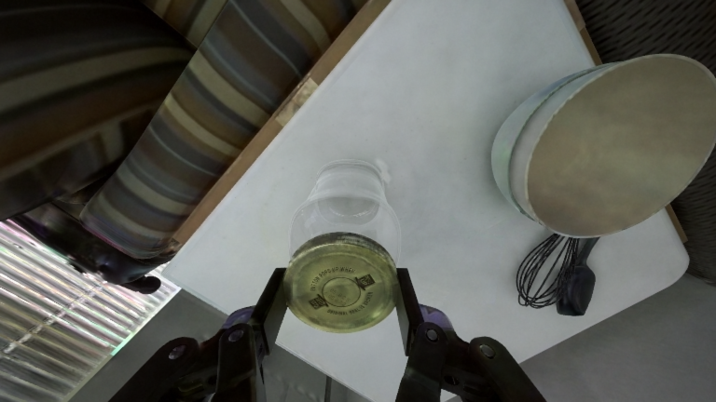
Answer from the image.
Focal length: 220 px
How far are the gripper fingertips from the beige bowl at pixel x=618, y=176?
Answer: Estimated at 301 mm.
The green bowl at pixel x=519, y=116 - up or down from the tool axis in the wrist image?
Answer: Needs to go up.
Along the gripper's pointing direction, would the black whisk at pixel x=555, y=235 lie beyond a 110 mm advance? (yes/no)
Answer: yes
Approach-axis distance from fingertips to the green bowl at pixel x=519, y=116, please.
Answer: About 103 mm along the axis.
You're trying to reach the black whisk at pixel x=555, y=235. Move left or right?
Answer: Should be right.
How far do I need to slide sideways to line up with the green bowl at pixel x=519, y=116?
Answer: Maybe 156 mm to the right.
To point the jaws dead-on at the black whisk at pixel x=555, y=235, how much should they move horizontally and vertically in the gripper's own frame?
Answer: Move the gripper 278 mm to the right and 61 mm down.
